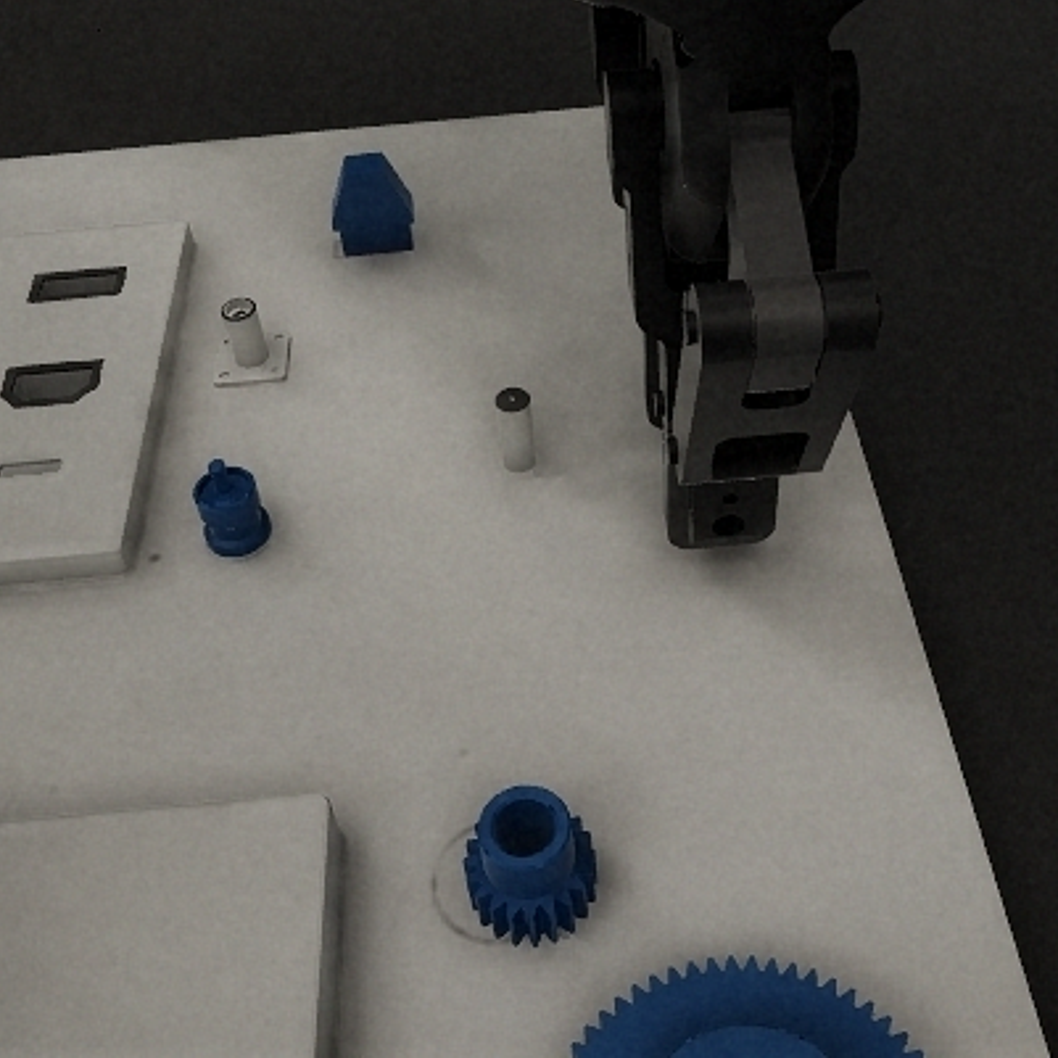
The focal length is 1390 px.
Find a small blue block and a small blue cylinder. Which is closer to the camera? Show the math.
Small blue block: at (365, 201), depth ≈ 35.7 cm
Small blue cylinder: at (217, 499), depth ≈ 29.2 cm
Depths: 29.2 < 35.7
Closer: small blue cylinder
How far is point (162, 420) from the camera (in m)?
0.329
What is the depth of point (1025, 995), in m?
0.223
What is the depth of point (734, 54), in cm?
18.9
